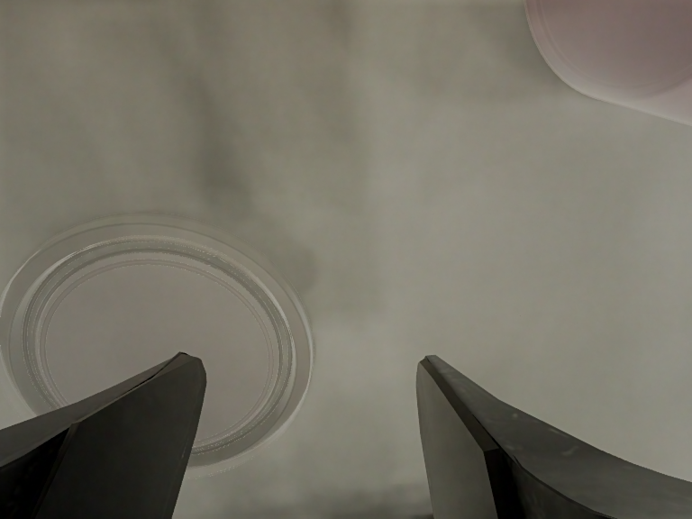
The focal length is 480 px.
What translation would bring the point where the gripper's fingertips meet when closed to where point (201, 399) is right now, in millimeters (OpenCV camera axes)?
(-27, 13, 4)

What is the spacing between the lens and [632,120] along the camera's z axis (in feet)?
0.539

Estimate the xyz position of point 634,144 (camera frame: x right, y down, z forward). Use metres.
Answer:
(0.102, -0.040, 0.168)

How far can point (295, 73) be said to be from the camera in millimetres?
148

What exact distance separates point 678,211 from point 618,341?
58mm

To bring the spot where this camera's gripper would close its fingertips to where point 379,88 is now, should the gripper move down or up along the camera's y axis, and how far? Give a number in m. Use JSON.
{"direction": "up", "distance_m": 0.078}

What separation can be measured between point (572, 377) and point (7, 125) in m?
0.230

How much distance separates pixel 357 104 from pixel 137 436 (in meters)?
0.114

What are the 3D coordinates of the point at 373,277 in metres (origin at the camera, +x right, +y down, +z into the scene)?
(0.010, 0.007, 0.178)

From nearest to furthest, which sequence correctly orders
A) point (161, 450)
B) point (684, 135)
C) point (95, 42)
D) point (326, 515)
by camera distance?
1. point (161, 450)
2. point (95, 42)
3. point (684, 135)
4. point (326, 515)

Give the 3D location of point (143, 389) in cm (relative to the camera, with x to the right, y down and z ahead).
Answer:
(-3.8, 2.4, 8.9)

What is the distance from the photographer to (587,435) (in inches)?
8.65

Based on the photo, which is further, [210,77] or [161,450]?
[210,77]

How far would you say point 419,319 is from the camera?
0.612ft

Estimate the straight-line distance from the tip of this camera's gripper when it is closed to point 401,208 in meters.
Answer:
0.071

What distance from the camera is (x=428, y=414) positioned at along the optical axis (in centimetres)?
10.7

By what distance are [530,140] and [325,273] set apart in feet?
0.280

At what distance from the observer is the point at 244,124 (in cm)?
15.2

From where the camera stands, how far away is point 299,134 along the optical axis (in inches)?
6.10

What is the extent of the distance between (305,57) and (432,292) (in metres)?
0.095

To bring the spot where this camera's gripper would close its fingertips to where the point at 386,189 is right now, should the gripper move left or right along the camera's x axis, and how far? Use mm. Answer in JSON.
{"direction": "right", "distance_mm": 24}

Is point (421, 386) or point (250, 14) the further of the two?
point (250, 14)

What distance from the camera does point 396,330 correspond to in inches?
7.38

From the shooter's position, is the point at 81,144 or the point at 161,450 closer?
the point at 161,450

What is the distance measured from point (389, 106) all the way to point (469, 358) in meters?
0.106

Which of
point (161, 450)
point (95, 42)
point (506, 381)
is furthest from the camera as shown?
point (506, 381)

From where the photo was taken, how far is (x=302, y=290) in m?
0.177
